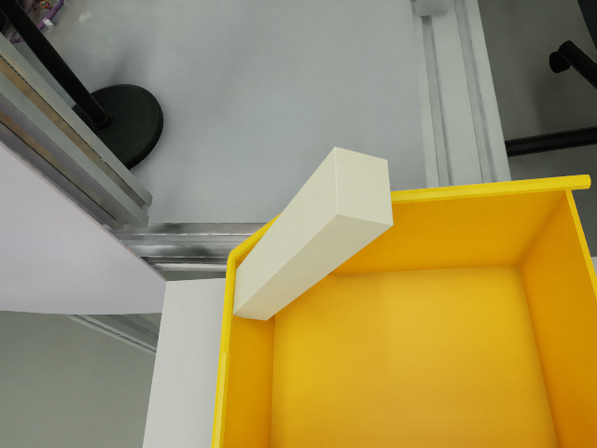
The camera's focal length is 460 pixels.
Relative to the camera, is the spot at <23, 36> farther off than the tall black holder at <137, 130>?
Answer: Nope
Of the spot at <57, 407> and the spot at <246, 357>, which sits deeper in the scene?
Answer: The spot at <57, 407>
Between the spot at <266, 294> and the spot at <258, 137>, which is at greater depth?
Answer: The spot at <258, 137>
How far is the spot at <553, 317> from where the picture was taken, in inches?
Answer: 10 in
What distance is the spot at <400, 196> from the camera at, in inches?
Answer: 9 in
